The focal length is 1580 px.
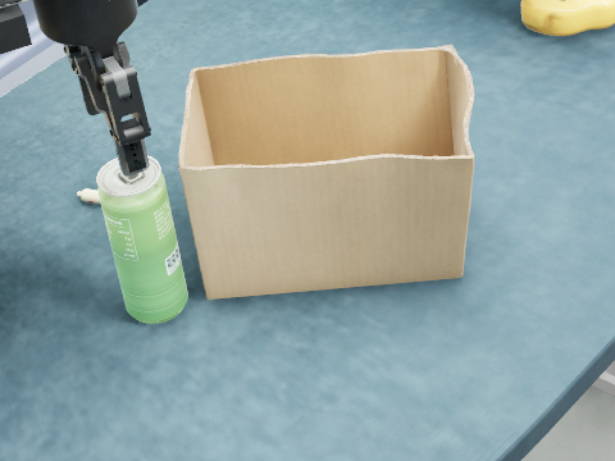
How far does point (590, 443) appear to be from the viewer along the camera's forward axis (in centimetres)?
217.7

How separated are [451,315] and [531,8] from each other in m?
0.42

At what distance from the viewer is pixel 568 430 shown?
7.215ft

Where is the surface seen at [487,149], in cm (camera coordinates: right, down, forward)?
(17.0, -7.7, 148.9)

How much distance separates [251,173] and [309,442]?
21.8 centimetres

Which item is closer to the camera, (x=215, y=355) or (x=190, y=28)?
(x=215, y=355)

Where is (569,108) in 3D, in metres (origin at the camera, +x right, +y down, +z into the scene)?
(0.252, -0.118, 1.522)

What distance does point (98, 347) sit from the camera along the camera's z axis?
134.5 centimetres

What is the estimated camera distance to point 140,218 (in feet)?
4.20

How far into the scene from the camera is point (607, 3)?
1.59 metres

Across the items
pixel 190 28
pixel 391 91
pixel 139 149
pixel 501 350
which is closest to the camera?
pixel 139 149

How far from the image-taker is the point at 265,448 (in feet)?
4.06

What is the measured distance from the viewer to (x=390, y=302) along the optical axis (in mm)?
1345

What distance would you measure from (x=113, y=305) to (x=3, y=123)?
0.32 metres

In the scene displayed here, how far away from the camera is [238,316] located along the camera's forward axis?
53.30 inches

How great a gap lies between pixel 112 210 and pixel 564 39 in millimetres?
564

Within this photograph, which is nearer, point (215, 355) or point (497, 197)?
point (215, 355)
